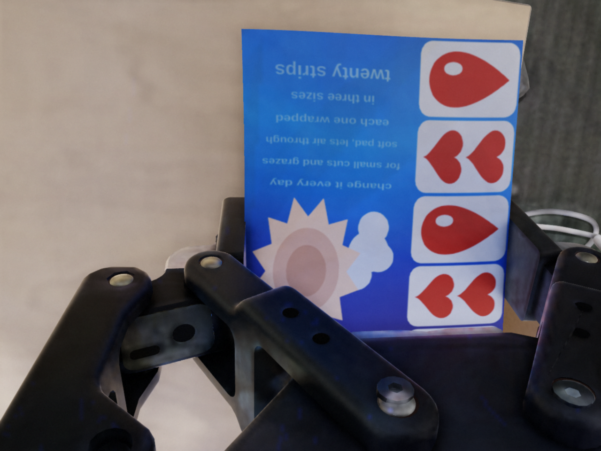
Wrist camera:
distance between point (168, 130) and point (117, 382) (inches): 4.5
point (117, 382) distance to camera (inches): 3.9
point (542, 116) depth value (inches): 37.5
